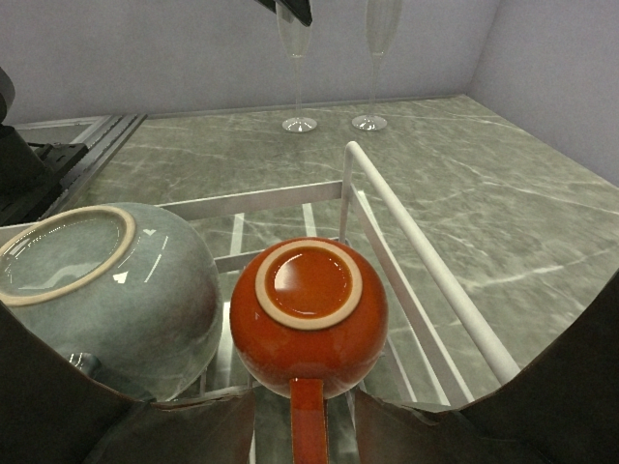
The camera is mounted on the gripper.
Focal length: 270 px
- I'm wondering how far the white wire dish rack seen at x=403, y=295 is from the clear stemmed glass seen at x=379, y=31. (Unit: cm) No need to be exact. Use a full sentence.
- The 3D distance between the clear stemmed glass seen at x=379, y=31 and the white wire dish rack seen at x=403, y=295 comes to 42 cm.
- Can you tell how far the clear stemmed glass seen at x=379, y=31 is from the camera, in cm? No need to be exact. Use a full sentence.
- Along the camera's viewing axis, the clear stemmed glass seen at x=379, y=31 is 39 cm out.
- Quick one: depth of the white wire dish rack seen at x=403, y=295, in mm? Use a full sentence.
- From the viewpoint of this photo, the white wire dish rack seen at x=403, y=295 is 118 mm away.
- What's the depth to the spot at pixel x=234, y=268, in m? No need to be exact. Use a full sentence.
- The spot at pixel x=234, y=268 sits 0.21 m from the camera.
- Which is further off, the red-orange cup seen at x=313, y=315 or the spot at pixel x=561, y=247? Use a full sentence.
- Between the red-orange cup seen at x=313, y=315 and the spot at pixel x=561, y=247, the greater distance from the camera belongs to the spot at pixel x=561, y=247.
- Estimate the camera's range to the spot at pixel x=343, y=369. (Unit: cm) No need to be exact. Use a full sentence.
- The range from the camera to the spot at pixel x=343, y=369 is 11 cm.
